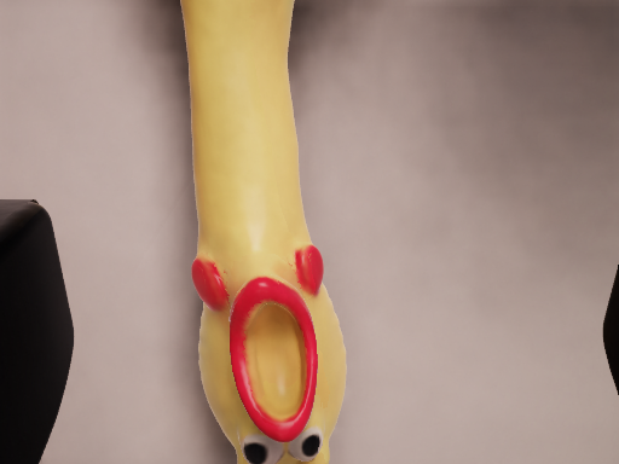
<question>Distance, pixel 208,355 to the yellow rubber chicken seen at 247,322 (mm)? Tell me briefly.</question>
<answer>26 mm or so.</answer>
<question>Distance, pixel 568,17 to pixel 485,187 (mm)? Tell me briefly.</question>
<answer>61 mm or so.</answer>
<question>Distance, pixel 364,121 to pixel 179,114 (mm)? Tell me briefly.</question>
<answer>54 mm or so.</answer>
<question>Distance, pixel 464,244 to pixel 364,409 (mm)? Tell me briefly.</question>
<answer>60 mm or so.</answer>
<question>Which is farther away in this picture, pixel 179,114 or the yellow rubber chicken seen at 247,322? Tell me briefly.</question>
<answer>Pixel 179,114 is further away.</answer>
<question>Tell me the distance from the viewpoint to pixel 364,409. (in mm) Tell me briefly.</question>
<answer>Approximately 219 mm.</answer>
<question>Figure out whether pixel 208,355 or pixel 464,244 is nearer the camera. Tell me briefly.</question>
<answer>It's pixel 208,355.</answer>
